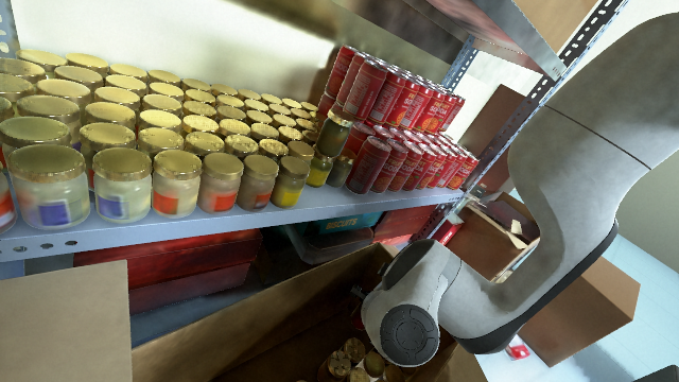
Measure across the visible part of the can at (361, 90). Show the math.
True size ~ 5.4 cm
Opposite edges: (353, 86), (376, 97)
Size in the image = sqrt((376 - 353)**2 + (97 - 86)**2) = 25 px
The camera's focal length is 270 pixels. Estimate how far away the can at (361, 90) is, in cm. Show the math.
Depth = focal length * true size / size in the image = 270 * 5.4 / 25 = 58.3 cm
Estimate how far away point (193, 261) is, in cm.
48.9
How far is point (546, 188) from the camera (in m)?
0.268
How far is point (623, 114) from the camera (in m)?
0.223
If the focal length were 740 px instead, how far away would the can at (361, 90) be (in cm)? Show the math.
Depth = focal length * true size / size in the image = 740 * 5.4 / 25 = 159.8 cm
